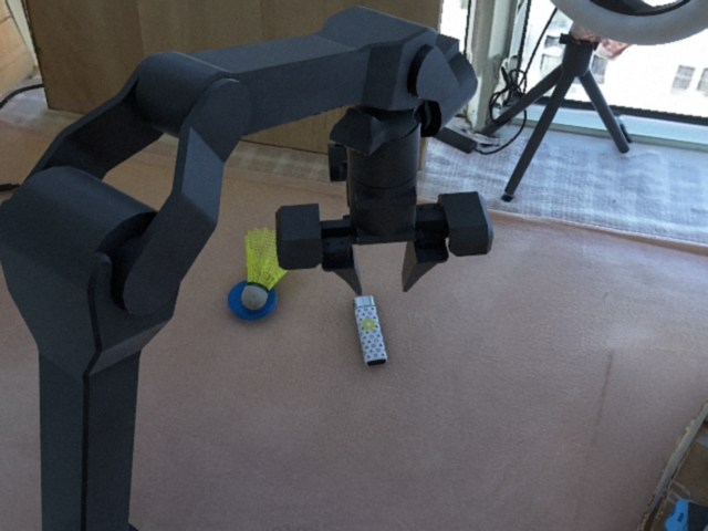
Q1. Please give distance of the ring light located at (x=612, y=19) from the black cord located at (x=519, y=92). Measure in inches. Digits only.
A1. 7.5

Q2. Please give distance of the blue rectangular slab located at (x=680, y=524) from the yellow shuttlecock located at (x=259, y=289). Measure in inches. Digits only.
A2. 17.4

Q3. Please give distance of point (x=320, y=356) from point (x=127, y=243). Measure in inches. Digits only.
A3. 16.6

